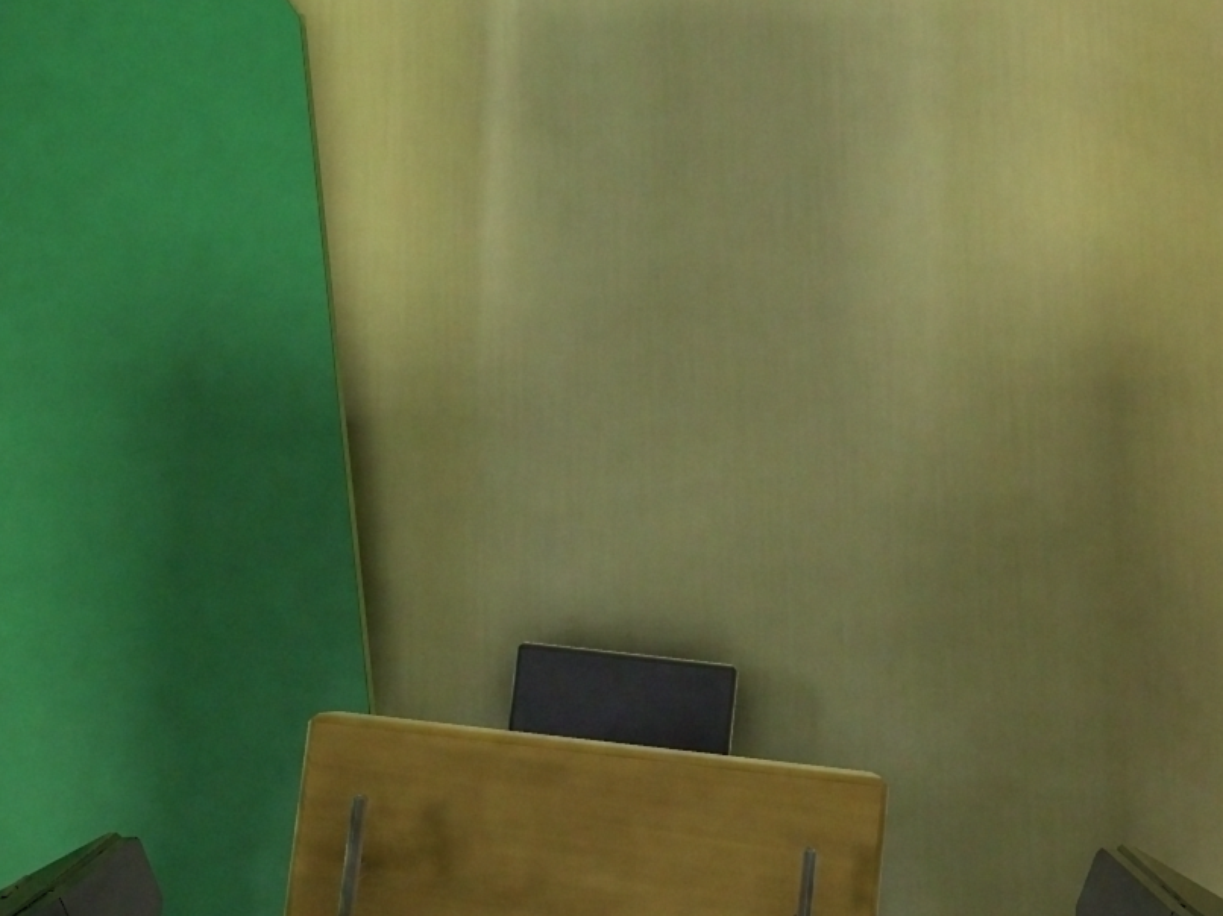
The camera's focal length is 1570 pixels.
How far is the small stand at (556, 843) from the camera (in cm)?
16.0
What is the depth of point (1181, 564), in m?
0.223
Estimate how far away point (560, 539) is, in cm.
22.8
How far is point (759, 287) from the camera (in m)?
0.230
